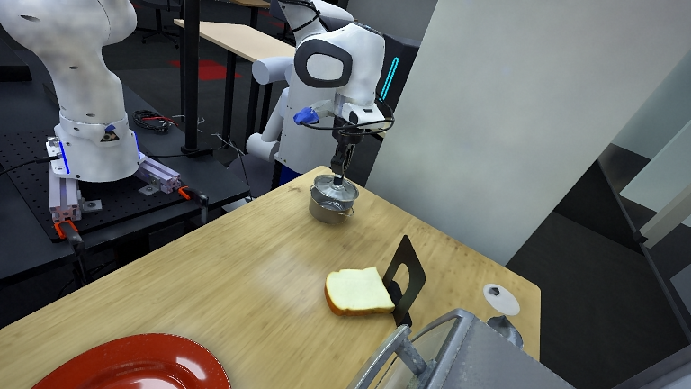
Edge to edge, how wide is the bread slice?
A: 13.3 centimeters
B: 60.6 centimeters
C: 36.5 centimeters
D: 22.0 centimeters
A

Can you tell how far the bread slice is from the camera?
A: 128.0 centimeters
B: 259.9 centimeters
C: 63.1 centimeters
C

